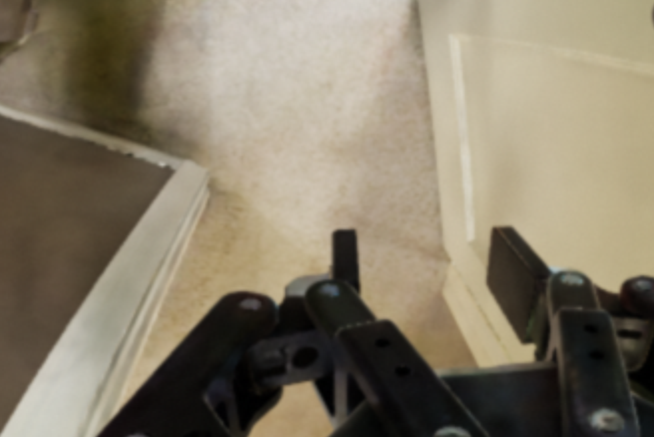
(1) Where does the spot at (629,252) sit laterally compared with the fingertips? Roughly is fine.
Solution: right 10 in
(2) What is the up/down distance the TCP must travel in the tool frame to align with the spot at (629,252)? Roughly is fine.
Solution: down 5 in
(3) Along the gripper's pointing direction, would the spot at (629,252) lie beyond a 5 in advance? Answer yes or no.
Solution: yes
